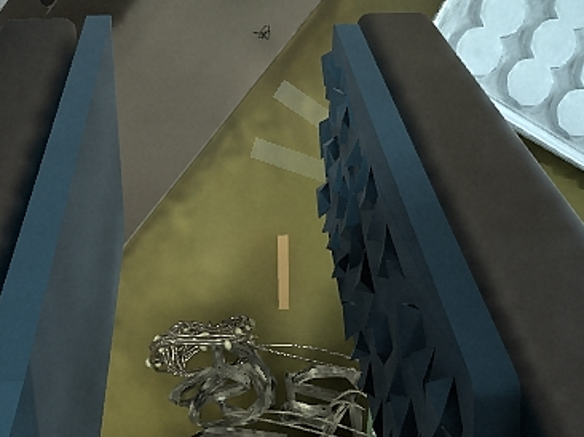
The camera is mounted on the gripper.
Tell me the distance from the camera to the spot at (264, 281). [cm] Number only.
30.6
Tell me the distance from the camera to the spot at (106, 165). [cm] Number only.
8.1
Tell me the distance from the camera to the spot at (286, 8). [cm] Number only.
99.6
